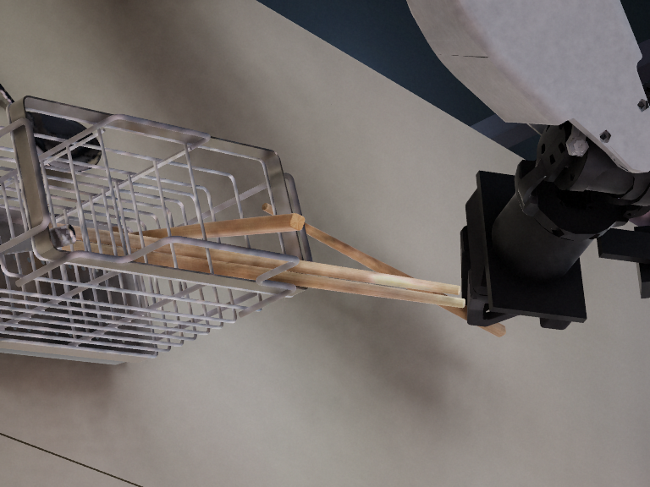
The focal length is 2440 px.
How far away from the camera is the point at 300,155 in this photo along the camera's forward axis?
1632mm

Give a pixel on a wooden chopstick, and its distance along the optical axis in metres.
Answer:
(304, 278), 1.315 metres

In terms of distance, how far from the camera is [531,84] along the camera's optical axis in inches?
55.50

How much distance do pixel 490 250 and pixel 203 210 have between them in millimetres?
186

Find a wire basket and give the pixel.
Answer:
[71,300]

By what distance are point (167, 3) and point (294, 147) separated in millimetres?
133

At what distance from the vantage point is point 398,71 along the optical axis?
330.7cm

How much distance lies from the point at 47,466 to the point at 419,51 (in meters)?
2.096

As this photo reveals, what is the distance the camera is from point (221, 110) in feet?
5.187

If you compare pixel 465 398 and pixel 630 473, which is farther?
pixel 630 473

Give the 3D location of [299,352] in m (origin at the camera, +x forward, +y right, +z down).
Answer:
(1.549, -0.016, 0.069)

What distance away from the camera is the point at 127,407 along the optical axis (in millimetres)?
1400

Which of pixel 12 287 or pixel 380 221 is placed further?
pixel 380 221

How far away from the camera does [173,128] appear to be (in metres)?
1.269

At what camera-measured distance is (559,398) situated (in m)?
1.777

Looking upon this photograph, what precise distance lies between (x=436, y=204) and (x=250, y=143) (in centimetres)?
20.1

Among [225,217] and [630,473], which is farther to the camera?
[630,473]

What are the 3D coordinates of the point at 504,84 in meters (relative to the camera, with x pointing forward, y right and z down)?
(1.421, 0.105, -0.092)

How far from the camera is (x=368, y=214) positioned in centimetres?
167.1
